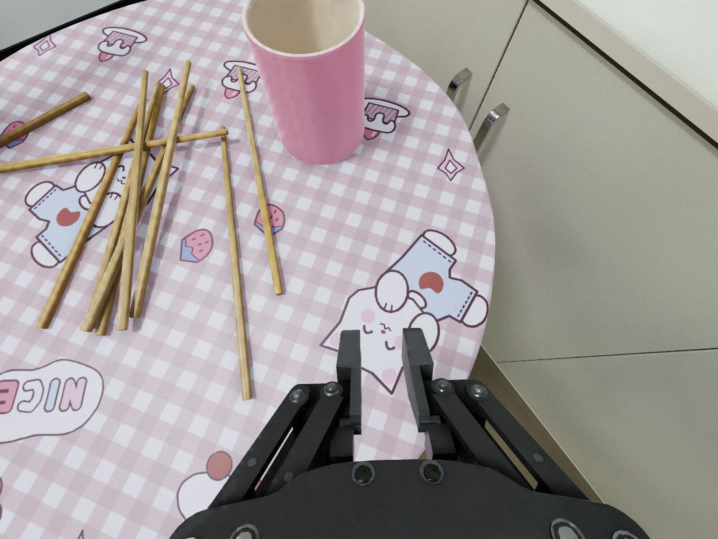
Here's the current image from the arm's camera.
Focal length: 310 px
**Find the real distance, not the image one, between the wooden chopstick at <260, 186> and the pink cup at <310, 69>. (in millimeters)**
115mm

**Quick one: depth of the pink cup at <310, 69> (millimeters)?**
209mm

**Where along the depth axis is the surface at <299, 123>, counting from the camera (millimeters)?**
256mm

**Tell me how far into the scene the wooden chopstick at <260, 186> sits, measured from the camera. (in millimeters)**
291mm

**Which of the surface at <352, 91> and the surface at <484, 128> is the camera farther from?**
The surface at <484, 128>

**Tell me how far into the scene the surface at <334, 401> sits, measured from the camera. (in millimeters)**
91mm

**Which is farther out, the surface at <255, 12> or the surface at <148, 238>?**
The surface at <148, 238>

